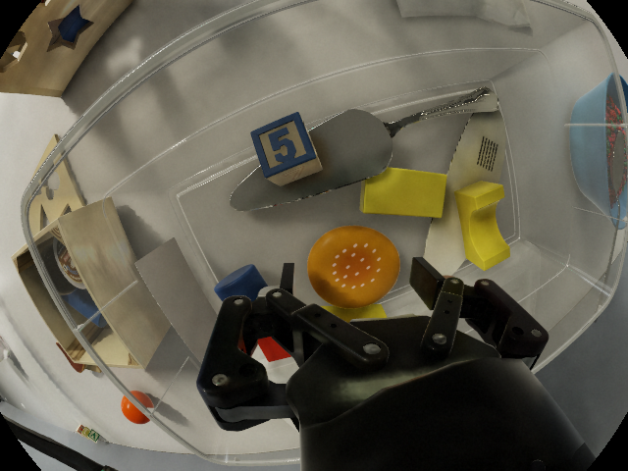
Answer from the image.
> What's the difference between how far the toy bun near 339,277 is and how far the spot at 218,371 is from the camera?
A: 10.3 centimetres
B: 4.7 centimetres
A: 10.3 centimetres
> Quick one: depth of the cake server near 359,141?
A: 14.9 centimetres
B: 7.1 centimetres
A: 14.9 centimetres
> Compare the depth of the spot at 455,463 and the spot at 496,125. Which is farther?
A: the spot at 455,463
B: the spot at 496,125
B: the spot at 496,125
> Distance of the toy bun near 339,277 relative to the cake server near 359,141?
A: 14.7 centimetres
B: 9.3 centimetres
B: 9.3 centimetres
> Tell me whether the spot at 467,428 is closer to the camera than the yellow block near 486,250.
A: Yes
B: No
A: Yes
> Can you tell how far the spot at 370,164 is from the camera?
A: 10.3 centimetres
B: 21.6 centimetres
C: 14.9 centimetres
D: 31.3 centimetres
C: 14.9 centimetres
> Report the depth value at the spot at 346,376.
A: 7.0 centimetres
B: 12.8 centimetres
A: 7.0 centimetres
> what depth is the spot at 420,396 at
A: 3.7 centimetres
B: 1.7 centimetres
C: 8.2 centimetres
A: 3.7 centimetres
